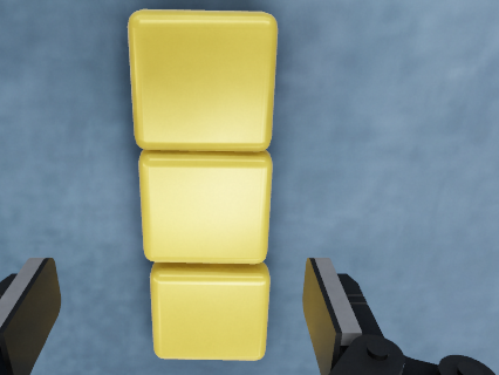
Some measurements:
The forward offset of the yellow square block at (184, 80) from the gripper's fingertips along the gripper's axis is three inches.
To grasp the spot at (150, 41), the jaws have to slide left.
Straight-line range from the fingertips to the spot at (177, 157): three inches.
